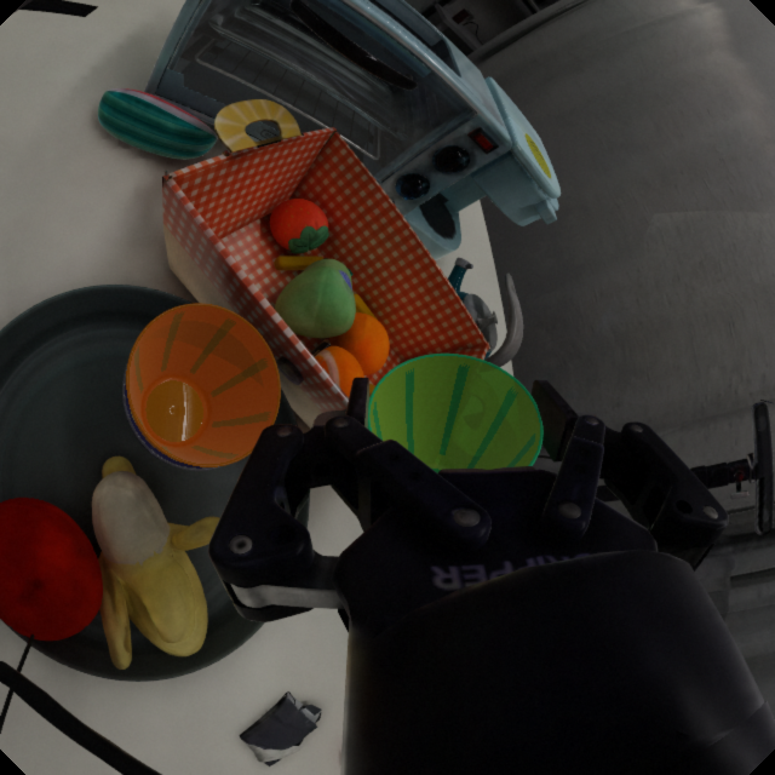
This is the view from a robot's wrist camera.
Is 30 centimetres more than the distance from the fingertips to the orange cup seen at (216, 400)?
yep

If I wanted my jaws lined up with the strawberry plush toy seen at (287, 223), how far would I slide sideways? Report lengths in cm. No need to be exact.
12 centimetres to the left

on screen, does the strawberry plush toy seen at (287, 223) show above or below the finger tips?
above

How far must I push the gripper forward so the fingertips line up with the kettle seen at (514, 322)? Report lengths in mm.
199 millimetres

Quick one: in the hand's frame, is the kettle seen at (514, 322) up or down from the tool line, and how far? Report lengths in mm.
19 millimetres down

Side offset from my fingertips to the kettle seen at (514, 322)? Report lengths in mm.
102 millimetres to the right

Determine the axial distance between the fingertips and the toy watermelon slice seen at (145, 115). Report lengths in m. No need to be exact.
0.12 metres

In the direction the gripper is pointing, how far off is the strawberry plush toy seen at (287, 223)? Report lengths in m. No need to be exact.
0.16 metres

